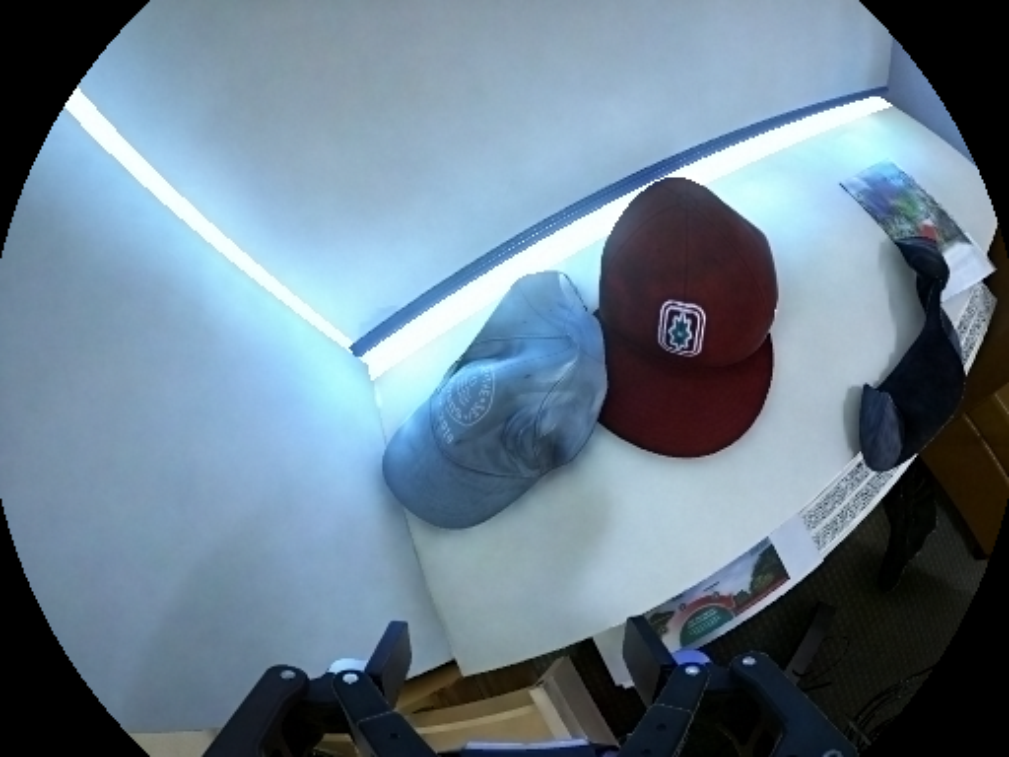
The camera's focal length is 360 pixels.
Report the longest visible dimension of the blue cap near x=511, y=381. Give it in metres. Digits only.
0.247
nearer the camera? the dark blue cloth near x=899, y=403 or the printed paper near x=858, y=184
dark blue cloth
